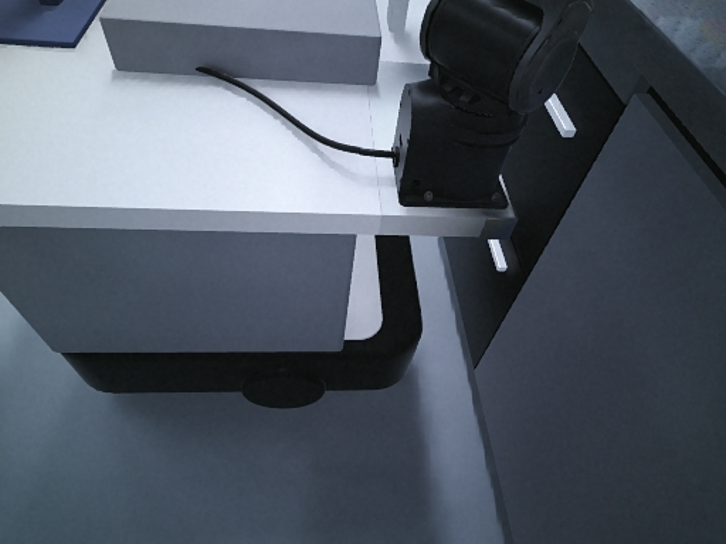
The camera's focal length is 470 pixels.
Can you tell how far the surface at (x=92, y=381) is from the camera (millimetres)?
I'd say 886 mm.
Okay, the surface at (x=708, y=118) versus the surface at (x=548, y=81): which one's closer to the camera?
Pretty sure it's the surface at (x=548, y=81).
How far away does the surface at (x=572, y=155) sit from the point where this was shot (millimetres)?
About 620 mm from the camera.
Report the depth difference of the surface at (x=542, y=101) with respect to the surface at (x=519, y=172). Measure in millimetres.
Something like -451 mm.
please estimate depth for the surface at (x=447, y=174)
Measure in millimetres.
382 mm, roughly.
